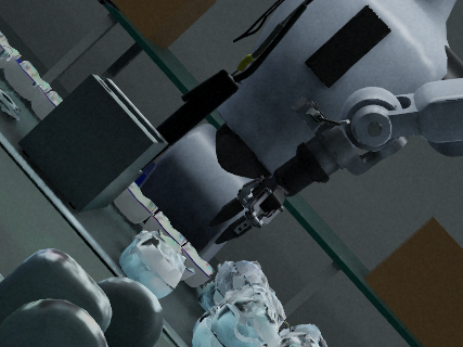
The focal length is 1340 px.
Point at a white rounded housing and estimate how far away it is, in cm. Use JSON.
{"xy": [168, 262], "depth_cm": 178.8}
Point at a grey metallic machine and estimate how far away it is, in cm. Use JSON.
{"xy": [98, 117], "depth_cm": 184.3}
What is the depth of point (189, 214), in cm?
231.1
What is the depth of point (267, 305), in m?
1.860
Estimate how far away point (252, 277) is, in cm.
206.6
